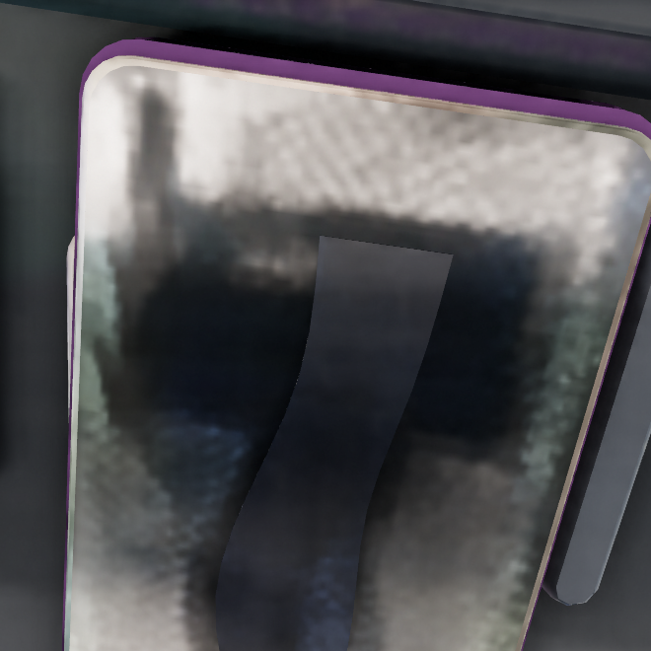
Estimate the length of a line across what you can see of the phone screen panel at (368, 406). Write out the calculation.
Actual size ~ 7.6 cm
Opposite edges: (70, 397), (593, 413)
Apparent size = sqrt((593 - 70)**2 + (413 - 397)**2) = 523 px
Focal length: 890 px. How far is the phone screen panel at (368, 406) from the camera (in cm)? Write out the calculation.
Depth = focal length * actual size / apparent size = 890 * 7.6 / 523 = 12.9 cm
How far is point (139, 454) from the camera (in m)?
0.13
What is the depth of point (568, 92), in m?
0.12
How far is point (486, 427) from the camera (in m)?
0.13
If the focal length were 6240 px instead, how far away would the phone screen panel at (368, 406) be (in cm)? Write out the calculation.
Depth = focal length * actual size / apparent size = 6240 * 7.6 / 523 = 90.7 cm
